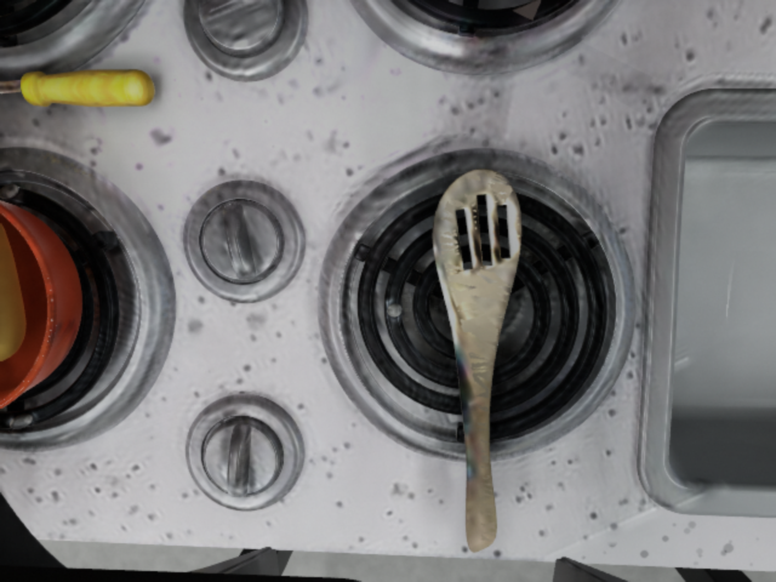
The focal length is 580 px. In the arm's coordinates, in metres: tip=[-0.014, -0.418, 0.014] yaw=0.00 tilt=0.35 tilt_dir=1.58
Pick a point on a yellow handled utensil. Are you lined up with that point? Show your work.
Yellow handled utensil: at (53, 87)
Going straight down, the gripper lands at: (415, 438)
Offset right in the image ≈ -0.153 m
Offset up in the image ≈ 0.147 m
Image right, in the arm's axes = (cos(yaw), sin(yaw)) = (cos(0.00), sin(0.00)) = (1.000, 0.000)
Image up, in the arm's axes = (-sin(yaw), cos(yaw)) = (0.000, 1.000)
Move = offset right × image right + offset up × image up = -0.153 × (1.000, 0.000) + 0.147 × (0.000, 1.000) = (-0.153, 0.147) m
New position = tip + move = (-0.014, -0.418) + (-0.153, 0.147) = (-0.167, -0.271) m
Distance to move = √((-0.153)² + 0.147²) = 0.212 m
Lined up (within 0.02 m)? 0.212 ≥ 0.02, so no
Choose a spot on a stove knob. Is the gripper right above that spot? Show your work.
Stove knob: at (232, 237)
Going straight down, the gripper lands at: (415, 438)
Offset right in the image ≈ -0.076 m
Offset up in the image ≈ 0.086 m
Image right, in the arm's axes = (cos(yaw), sin(yaw)) = (cos(0.00), sin(0.00)) = (1.000, 0.000)
Image up, in the arm's axes = (-sin(yaw), cos(yaw)) = (0.000, 1.000)
Move = offset right × image right + offset up × image up = -0.076 × (1.000, 0.000) + 0.086 × (0.000, 1.000) = (-0.076, 0.086) m
New position = tip + move = (-0.014, -0.418) + (-0.076, 0.086) = (-0.090, -0.332) m
Distance to move = √((-0.076)² + 0.086²) = 0.115 m
Lined up (within 0.02 m)? 0.115 ≥ 0.02, so no
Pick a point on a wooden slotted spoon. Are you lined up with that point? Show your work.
Wooden slotted spoon: at (474, 325)
Going straight down, the gripper lands at: (415, 438)
Offset right in the image ≈ 0.023 m
Offset up in the image ≈ 0.052 m
Image right, in the arm's axes = (cos(yaw), sin(yaw)) = (cos(0.00), sin(0.00)) = (1.000, 0.000)
Image up, in the arm's axes = (-sin(yaw), cos(yaw)) = (0.000, 1.000)
Move = offset right × image right + offset up × image up = 0.023 × (1.000, 0.000) + 0.052 × (0.000, 1.000) = (0.023, 0.052) m
New position = tip + move = (-0.014, -0.418) + (0.023, 0.052) = (0.009, -0.366) m
Distance to move = √(0.023² + 0.052²) = 0.057 m
Lined up (within 0.02 m)? 0.057 ≥ 0.02, so no
